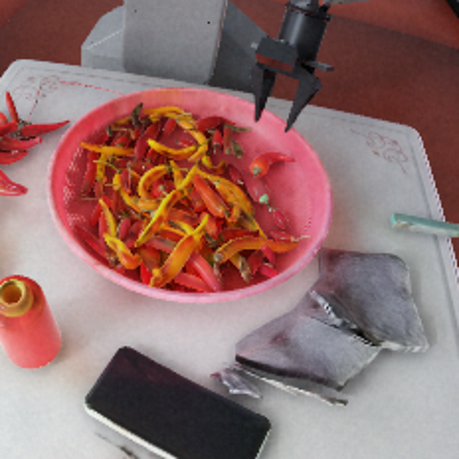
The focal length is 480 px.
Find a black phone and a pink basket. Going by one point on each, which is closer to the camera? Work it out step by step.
Black phone: at (169, 422), depth ≈ 41.0 cm
Pink basket: at (305, 216), depth ≈ 63.1 cm
Compare the depths: 41.0 < 63.1
Answer: black phone
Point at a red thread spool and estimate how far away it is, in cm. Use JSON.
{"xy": [22, 307], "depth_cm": 36.3}
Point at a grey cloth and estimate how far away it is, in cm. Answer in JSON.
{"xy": [339, 301], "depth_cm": 53.9}
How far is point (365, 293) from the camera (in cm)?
56.4
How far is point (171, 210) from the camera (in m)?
0.551
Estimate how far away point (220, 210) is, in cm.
56.7
